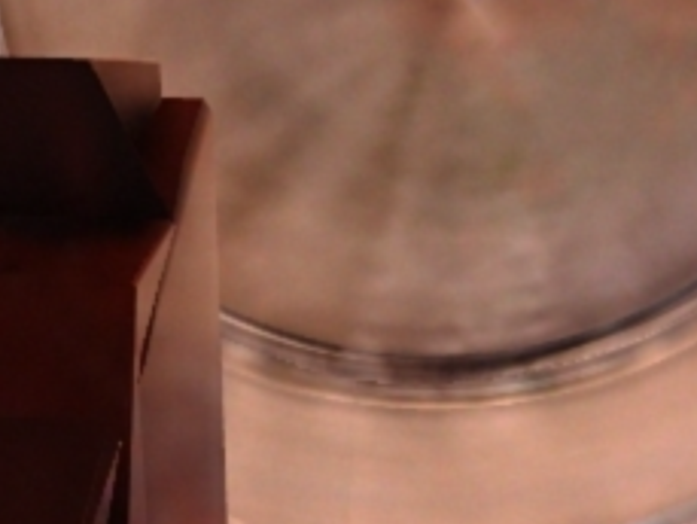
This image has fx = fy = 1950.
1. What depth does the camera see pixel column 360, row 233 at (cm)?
About 18.6 centimetres.
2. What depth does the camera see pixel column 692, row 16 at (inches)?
About 6.8 inches.
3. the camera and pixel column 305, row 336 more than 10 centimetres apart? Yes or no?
Yes.
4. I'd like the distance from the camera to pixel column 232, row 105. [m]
About 0.179 metres.
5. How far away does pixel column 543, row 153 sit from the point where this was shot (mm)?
About 182 millimetres.
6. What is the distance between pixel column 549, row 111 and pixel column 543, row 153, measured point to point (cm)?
About 0.4 centimetres.
